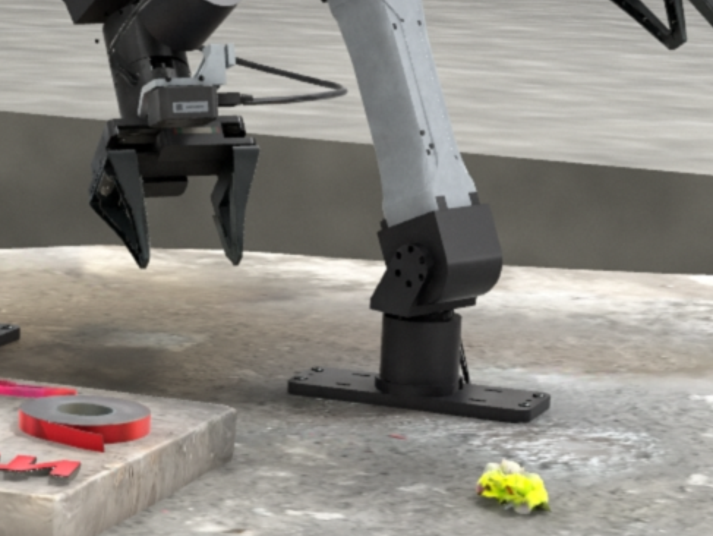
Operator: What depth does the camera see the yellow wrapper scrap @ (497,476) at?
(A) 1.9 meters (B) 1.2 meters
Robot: A
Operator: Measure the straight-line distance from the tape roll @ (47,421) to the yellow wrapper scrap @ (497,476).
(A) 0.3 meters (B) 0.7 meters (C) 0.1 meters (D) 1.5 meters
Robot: A
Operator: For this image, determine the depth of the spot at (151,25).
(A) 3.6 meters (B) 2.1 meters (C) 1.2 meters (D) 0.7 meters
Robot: B
